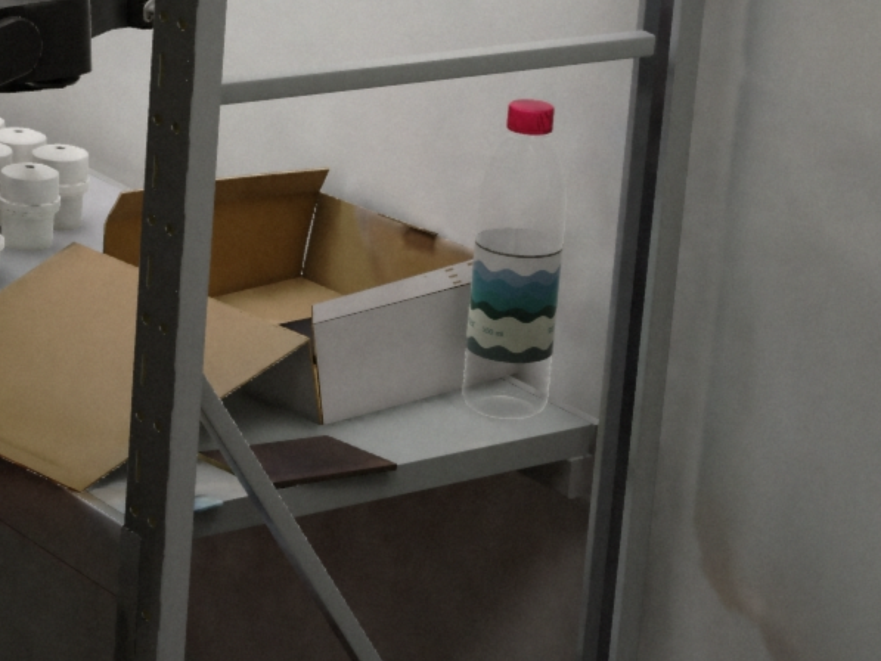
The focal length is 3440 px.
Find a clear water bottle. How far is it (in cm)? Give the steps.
Pixel: (536, 245)
Opposite edges: (502, 418), (529, 135)
Apparent span = sqrt((529 - 502)**2 + (418 - 135)**2) = 284 px
Actual span ~ 20.4 cm
Depth = focal length * actual span / apparent span = 3440 * 20.4 / 284 = 247.1 cm
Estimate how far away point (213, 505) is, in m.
2.25
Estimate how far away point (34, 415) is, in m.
2.35
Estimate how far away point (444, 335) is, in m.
2.48
